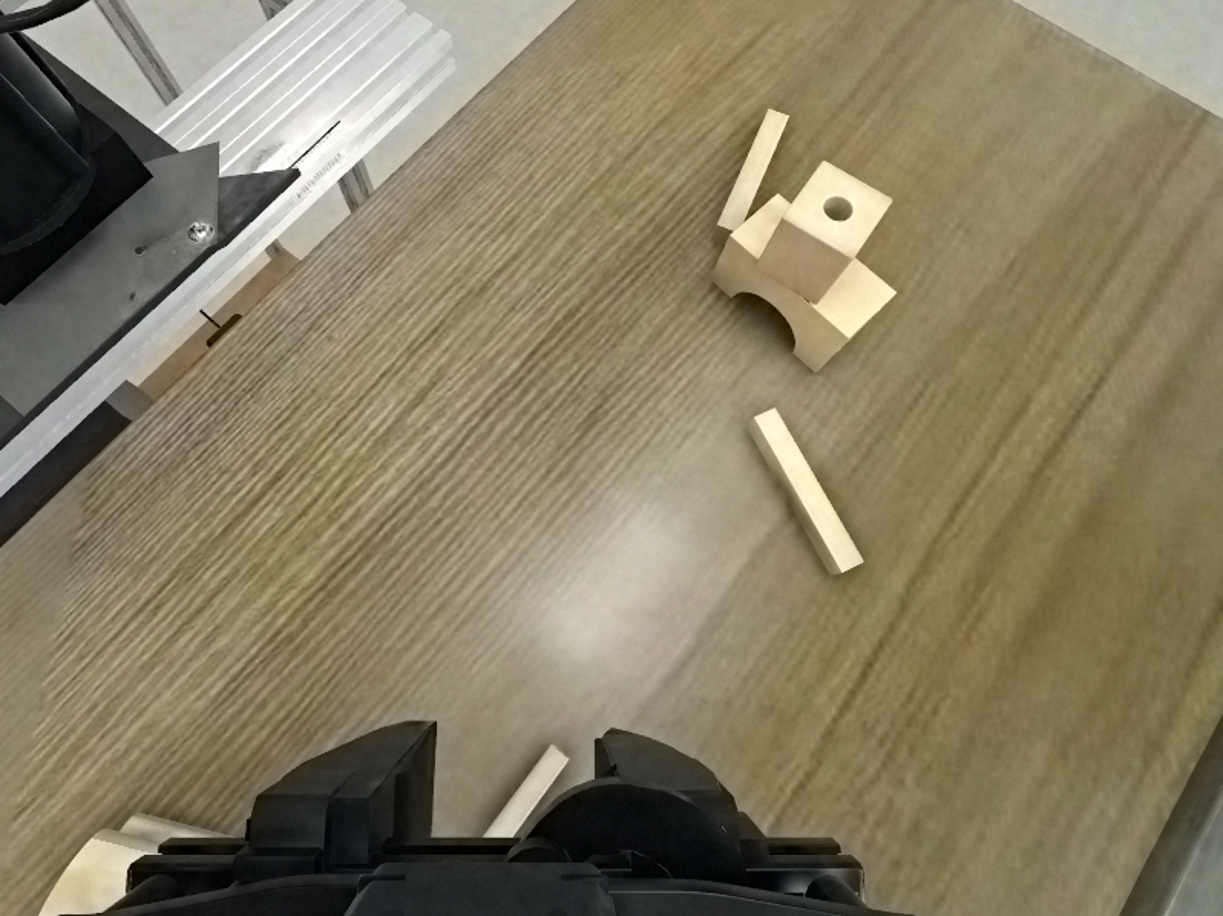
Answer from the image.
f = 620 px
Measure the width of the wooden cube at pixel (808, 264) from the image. 0.03 m
